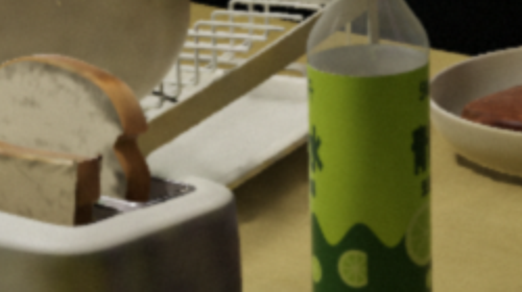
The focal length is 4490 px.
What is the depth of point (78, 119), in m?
2.063
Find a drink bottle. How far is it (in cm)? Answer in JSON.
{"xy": [383, 71], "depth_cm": 229.3}
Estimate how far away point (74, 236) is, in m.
1.973
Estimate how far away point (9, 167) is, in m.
2.029
